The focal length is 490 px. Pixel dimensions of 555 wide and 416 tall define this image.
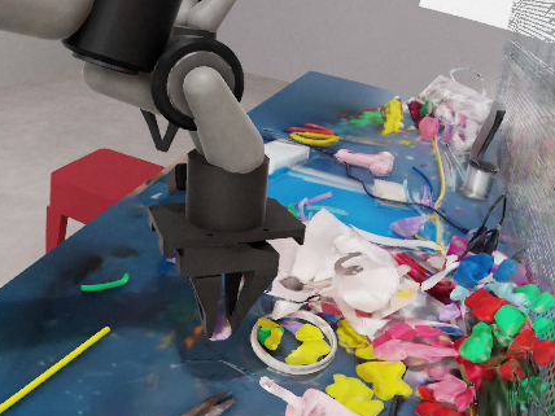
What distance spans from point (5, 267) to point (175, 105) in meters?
1.813

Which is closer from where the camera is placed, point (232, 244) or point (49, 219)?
point (232, 244)

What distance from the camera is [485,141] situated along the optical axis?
100.8 centimetres

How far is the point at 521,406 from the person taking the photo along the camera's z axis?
0.422 meters

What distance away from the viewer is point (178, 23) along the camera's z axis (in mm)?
529

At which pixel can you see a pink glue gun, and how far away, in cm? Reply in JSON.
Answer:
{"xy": [371, 161], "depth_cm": 94.7}

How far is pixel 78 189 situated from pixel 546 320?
134.5cm

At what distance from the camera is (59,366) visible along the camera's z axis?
1.364ft

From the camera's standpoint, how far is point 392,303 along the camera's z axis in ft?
1.672

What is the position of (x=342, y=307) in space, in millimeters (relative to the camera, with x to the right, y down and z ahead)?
(72, 109, 530)

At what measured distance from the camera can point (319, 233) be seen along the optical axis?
0.569 m

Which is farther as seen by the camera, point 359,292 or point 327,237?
point 327,237

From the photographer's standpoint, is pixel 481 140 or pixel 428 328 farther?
pixel 481 140

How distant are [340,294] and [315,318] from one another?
38 mm

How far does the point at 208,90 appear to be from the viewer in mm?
270

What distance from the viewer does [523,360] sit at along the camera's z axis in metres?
0.455

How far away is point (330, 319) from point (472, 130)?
807 mm

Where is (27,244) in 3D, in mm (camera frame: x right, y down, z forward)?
(-1057, 164, 1912)
